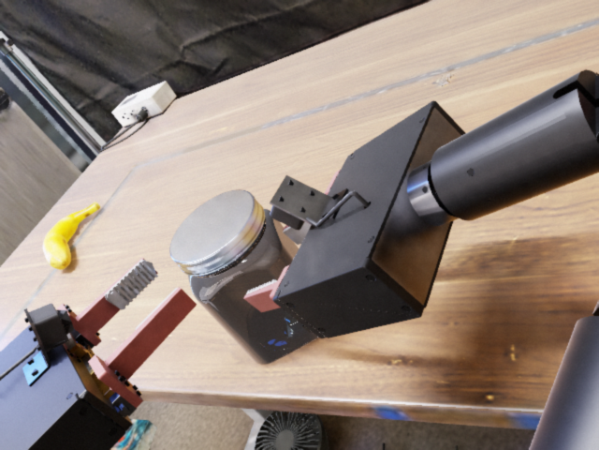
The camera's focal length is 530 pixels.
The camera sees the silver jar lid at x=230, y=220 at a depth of 41.4 centimetres.
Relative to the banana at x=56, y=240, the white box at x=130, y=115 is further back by 36.4 centimetres.
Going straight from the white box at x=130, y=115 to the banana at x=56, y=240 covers 45.9 centimetres.
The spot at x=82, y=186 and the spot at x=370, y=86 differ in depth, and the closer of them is the spot at x=370, y=86.
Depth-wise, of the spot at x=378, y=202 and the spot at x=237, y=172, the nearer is the spot at x=378, y=202.
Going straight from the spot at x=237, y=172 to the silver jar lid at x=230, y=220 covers 37.9 centimetres.
